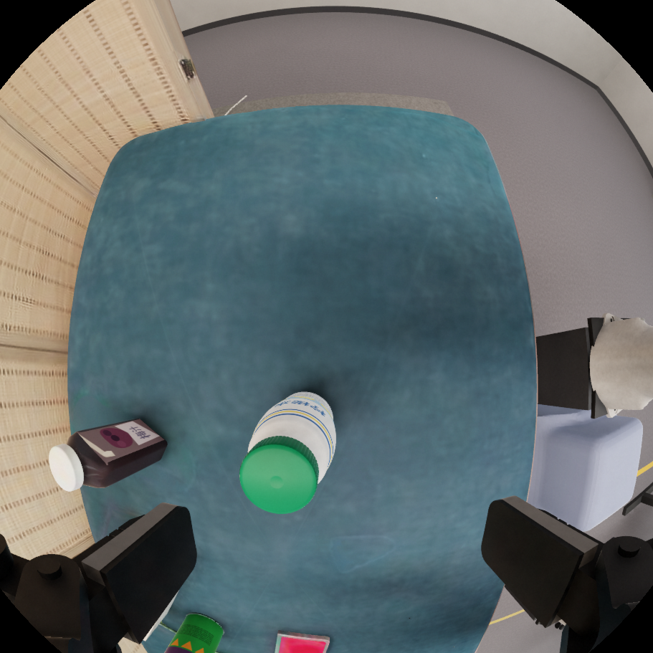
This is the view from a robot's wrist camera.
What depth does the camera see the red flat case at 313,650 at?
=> In this image, the depth of the red flat case at 313,650 is roughly 241 millimeters.
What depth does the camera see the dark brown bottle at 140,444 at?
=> In this image, the depth of the dark brown bottle at 140,444 is roughly 260 millimeters.
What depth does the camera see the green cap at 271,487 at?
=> In this image, the depth of the green cap at 271,487 is roughly 125 millimeters.
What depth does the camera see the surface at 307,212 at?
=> In this image, the depth of the surface at 307,212 is roughly 355 millimeters.
